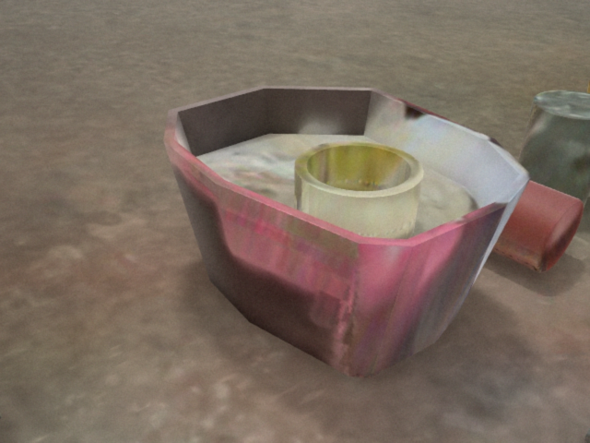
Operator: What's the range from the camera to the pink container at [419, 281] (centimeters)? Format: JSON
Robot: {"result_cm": 34.3}
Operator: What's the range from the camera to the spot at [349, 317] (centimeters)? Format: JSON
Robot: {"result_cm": 35.3}
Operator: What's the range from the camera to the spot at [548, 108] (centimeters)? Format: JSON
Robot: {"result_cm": 51.9}
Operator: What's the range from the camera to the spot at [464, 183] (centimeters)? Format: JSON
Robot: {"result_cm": 43.1}
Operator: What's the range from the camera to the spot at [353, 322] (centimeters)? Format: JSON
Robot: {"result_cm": 35.4}
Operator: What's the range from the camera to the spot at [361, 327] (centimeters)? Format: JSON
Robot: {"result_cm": 35.6}
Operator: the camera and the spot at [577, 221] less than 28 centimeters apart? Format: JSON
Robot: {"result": false}
